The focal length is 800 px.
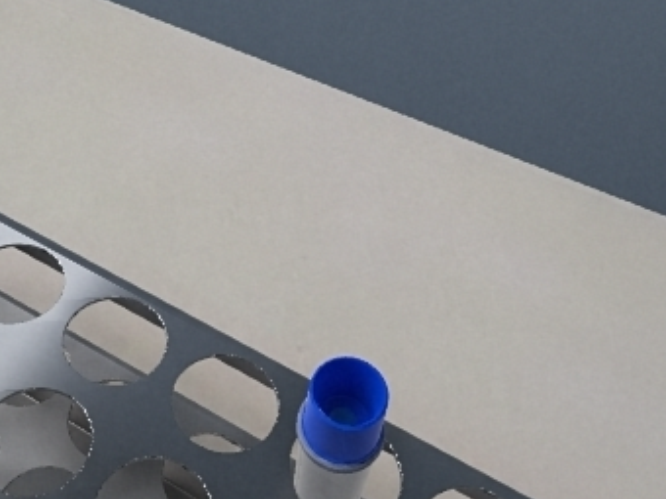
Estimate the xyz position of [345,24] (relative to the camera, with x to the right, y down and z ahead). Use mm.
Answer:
(9, -199, 698)

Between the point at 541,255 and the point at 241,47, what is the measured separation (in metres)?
0.503

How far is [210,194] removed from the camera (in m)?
0.314

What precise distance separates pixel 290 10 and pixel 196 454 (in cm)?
61.4

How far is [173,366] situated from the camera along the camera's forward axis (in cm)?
16.2

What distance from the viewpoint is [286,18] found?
717mm

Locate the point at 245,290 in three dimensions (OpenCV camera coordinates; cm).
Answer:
(-3.2, 1.4, 28.8)

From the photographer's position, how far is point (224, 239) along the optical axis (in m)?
0.301

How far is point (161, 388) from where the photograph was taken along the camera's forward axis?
0.521ft

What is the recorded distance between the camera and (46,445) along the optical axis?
181mm

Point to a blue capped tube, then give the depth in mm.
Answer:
(330,494), 140 mm

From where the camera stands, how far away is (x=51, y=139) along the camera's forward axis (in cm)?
31.5

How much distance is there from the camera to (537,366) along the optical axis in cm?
29.4
